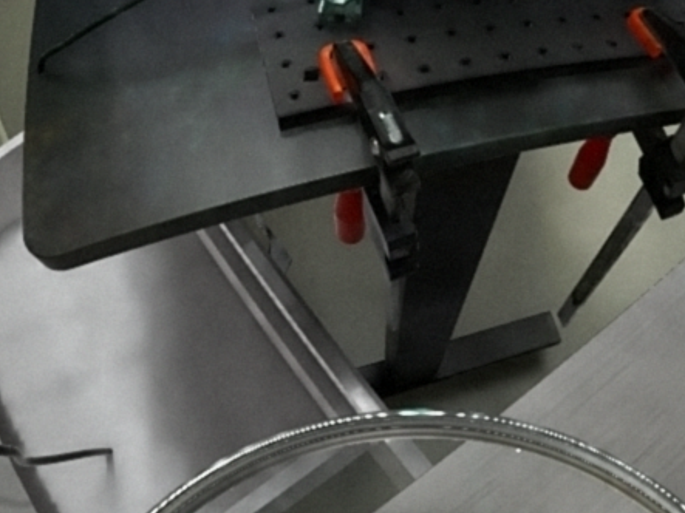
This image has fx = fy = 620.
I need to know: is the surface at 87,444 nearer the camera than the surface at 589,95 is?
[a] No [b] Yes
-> [a] No
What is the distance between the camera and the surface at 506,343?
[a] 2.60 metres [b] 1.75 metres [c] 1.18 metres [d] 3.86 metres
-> [c] 1.18 metres
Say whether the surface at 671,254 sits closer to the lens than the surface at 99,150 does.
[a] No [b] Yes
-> [a] No
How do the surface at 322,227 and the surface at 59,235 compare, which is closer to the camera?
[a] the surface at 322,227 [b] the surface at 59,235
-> [b] the surface at 59,235
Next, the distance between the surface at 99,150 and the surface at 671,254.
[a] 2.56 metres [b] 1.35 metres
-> [b] 1.35 metres
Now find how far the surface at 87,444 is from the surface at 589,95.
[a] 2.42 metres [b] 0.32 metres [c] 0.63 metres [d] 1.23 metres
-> [c] 0.63 metres
